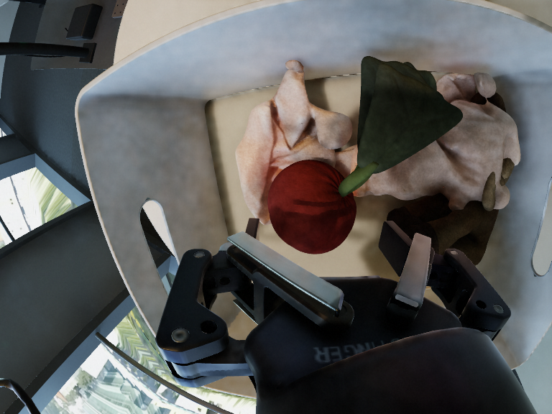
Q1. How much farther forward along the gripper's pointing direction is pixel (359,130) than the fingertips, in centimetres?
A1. approx. 1.0 centimetres

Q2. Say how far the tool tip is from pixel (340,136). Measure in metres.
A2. approx. 0.068 metres

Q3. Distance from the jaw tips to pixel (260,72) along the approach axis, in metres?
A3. approx. 0.046 metres

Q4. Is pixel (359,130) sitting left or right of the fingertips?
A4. right

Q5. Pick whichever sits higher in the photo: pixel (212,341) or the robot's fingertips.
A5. the robot's fingertips

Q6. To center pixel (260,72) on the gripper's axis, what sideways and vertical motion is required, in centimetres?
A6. left 4.5 centimetres; up 11.3 centimetres

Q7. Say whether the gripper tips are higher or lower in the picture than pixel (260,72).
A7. lower

